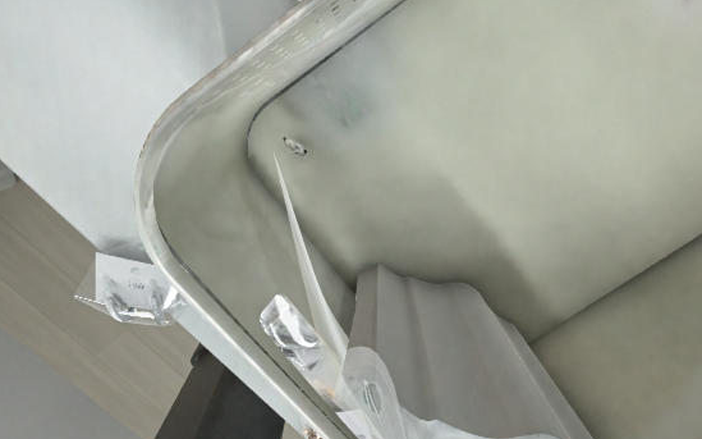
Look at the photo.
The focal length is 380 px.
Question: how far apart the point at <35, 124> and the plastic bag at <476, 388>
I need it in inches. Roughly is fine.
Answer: The Euclidean distance from the point at <35, 124> to the plastic bag at <476, 388> measures 11 inches.

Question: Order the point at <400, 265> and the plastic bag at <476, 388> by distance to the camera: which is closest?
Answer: Out of the point at <400, 265> and the plastic bag at <476, 388>, closest to the camera is the plastic bag at <476, 388>.

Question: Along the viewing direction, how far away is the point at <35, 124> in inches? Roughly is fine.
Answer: Along the camera's viewing axis, the point at <35, 124> is 10 inches out.

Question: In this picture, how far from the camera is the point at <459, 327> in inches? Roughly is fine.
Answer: The point at <459, 327> appears at a camera distance of 9 inches.

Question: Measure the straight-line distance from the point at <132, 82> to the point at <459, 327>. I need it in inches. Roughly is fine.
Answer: The point at <132, 82> and the point at <459, 327> sit about 10 inches from each other.

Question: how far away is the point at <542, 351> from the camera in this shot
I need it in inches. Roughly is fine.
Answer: From where the picture was taken, the point at <542, 351> is about 11 inches away.

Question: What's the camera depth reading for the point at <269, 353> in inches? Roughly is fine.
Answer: From the viewpoint of this photo, the point at <269, 353> is 7 inches away.

